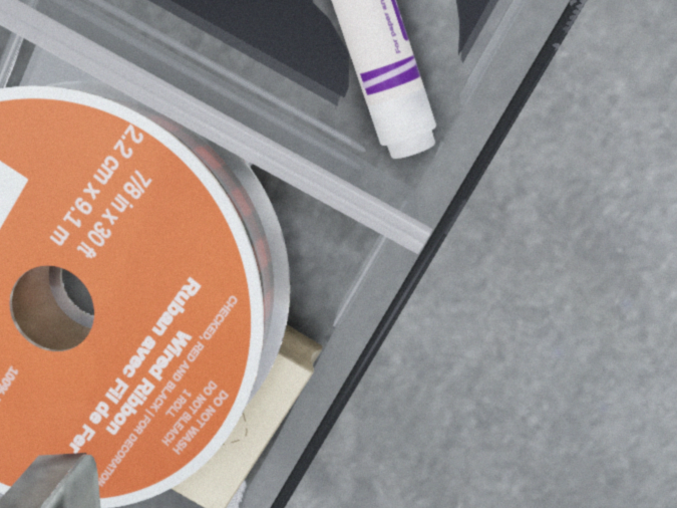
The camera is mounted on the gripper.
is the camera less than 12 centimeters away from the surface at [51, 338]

nope

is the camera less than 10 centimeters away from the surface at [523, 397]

nope

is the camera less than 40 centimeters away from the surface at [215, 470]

yep

